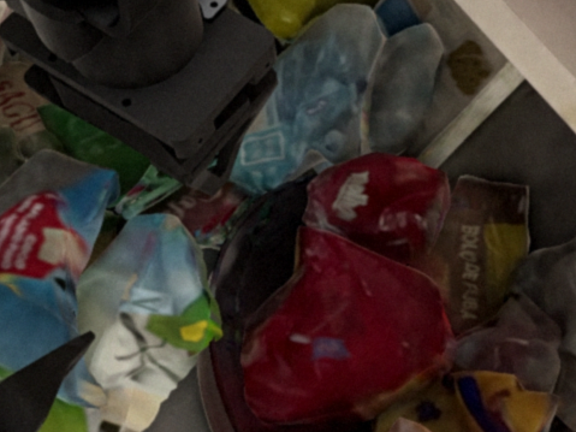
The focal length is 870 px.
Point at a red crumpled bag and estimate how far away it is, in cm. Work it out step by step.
Position in the image: (376, 350)
Endpoints: (257, 309), (423, 382)
Span in the image = √((423 - 257)² + (382 - 309)²) = 181 px
Actual span ≈ 12.3 cm
Depth = focal length × actual span / span in the image = 870 × 12.3 / 181 = 59.1 cm
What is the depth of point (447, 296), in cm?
67.8
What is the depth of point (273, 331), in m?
0.547
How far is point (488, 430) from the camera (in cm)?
54.2
